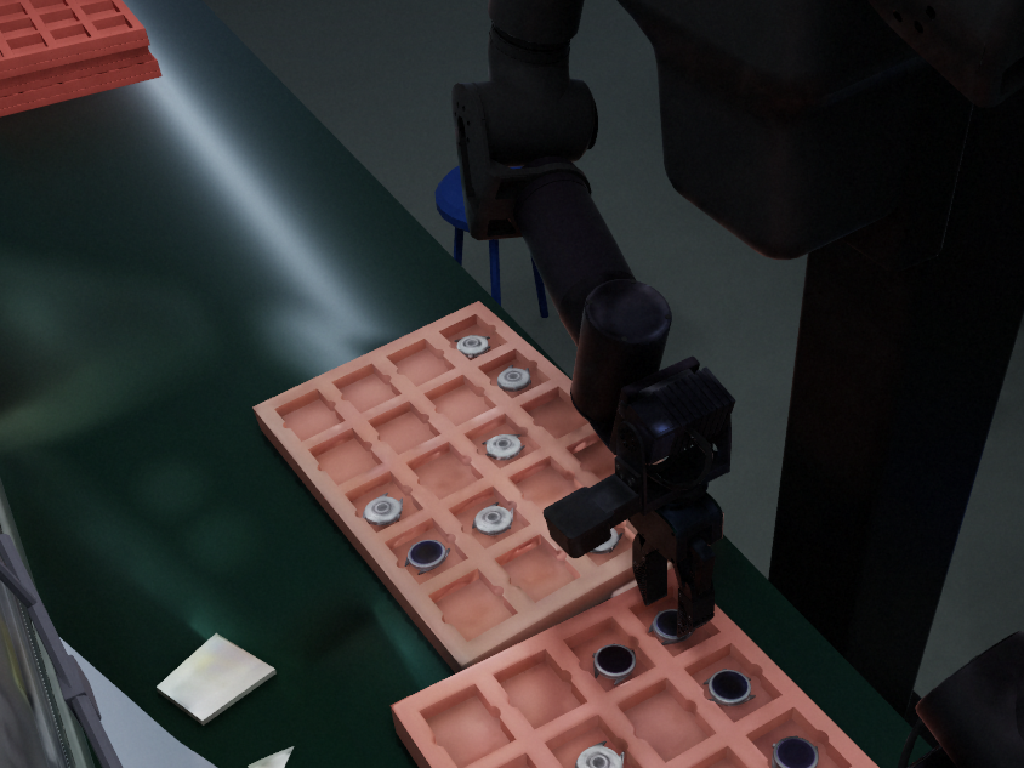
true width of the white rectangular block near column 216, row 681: 0.086 meters
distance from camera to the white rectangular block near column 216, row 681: 1.111 meters
